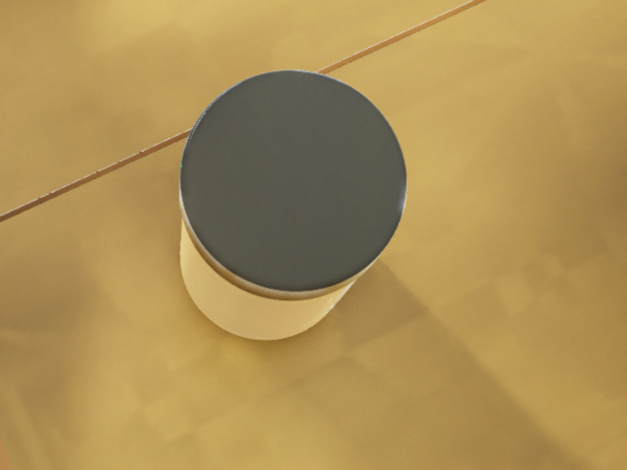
I'd like the distance from the camera to the jar seen at column 261, row 206.
(1) 25 cm (2) 41 cm
Answer: (1) 25 cm
Kindly provide the distance between pixel column 418, row 385 and the jar seen at column 261, row 206.
(1) 10 cm (2) 5 cm
Answer: (1) 10 cm
Looking at this photo, what's the depth of pixel column 426, row 247?
(1) 34 cm (2) 19 cm (3) 61 cm (4) 11 cm
Answer: (1) 34 cm
How far away from the viewer does pixel column 418, row 385 sit?
(1) 57 cm (2) 34 cm (3) 97 cm
Answer: (2) 34 cm
Estimate, in the real 3D scene, the distance from pixel column 125, row 288 to pixel column 422, row 393.
(1) 13 cm (2) 21 cm (3) 8 cm
Answer: (3) 8 cm
How long would a straight line from pixel column 426, row 247 to pixel column 606, row 28 be?
(1) 8 cm (2) 30 cm (3) 16 cm
Answer: (1) 8 cm
